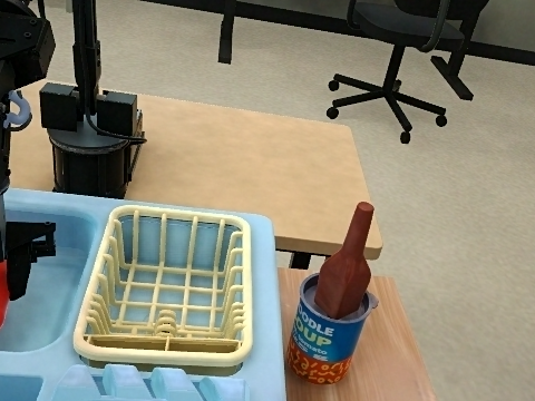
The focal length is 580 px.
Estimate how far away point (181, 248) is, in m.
0.578
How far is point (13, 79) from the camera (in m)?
0.412
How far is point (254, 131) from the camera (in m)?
1.005
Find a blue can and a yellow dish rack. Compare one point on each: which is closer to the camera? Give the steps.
Blue can: pixel (312, 349), depth ≈ 51.1 cm
Yellow dish rack: pixel (107, 343), depth ≈ 42.8 cm
Comparison: 42.8 < 51.1
Closer: yellow dish rack
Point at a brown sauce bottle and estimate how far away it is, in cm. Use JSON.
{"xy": [351, 266], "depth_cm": 48.1}
